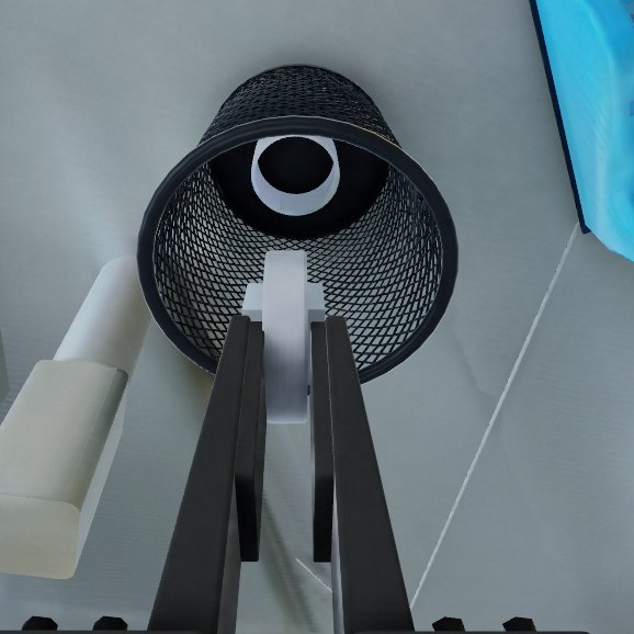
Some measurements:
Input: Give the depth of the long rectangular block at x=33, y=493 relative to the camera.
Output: 6.9 inches
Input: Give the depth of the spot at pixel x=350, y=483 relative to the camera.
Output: 3.9 inches
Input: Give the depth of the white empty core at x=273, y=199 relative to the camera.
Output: 10.2 inches
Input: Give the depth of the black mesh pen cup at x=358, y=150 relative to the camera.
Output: 10.2 inches
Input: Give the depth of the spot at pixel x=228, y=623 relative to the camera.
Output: 3.7 inches
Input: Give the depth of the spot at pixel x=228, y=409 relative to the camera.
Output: 4.4 inches
